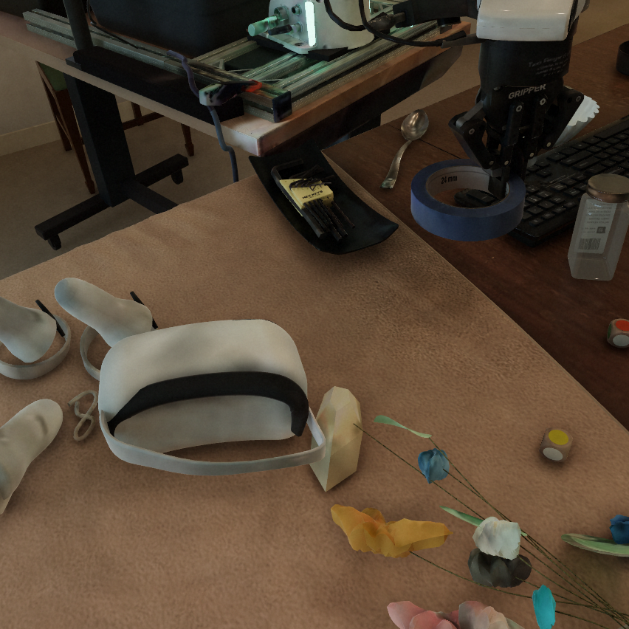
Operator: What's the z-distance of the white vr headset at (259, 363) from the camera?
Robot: The distance between the lens and the white vr headset at (259, 363) is 50.2 cm.
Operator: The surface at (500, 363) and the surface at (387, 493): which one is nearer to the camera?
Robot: From the camera's viewpoint, the closer of the surface at (500, 363) and the surface at (387, 493) is the surface at (387, 493).
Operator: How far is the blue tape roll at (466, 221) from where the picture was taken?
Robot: The estimated depth of the blue tape roll at (466, 221) from the camera is 58.6 cm.
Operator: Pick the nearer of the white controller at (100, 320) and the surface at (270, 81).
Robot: Of the white controller at (100, 320) and the surface at (270, 81), the camera is closer to the white controller at (100, 320).
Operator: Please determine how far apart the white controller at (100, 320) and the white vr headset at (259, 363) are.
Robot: The white vr headset at (259, 363) lies at a distance from the white controller at (100, 320) of about 16.6 cm.
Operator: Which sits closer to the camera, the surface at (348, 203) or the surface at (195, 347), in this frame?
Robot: Comparing how far the surface at (348, 203) and the surface at (195, 347) are from the camera, the nearer is the surface at (195, 347).
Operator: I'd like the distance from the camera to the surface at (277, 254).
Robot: The camera's distance to the surface at (277, 254) comes out to 75.2 cm.
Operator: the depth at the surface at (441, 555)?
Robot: The surface at (441, 555) appears at a camera distance of 47.7 cm.
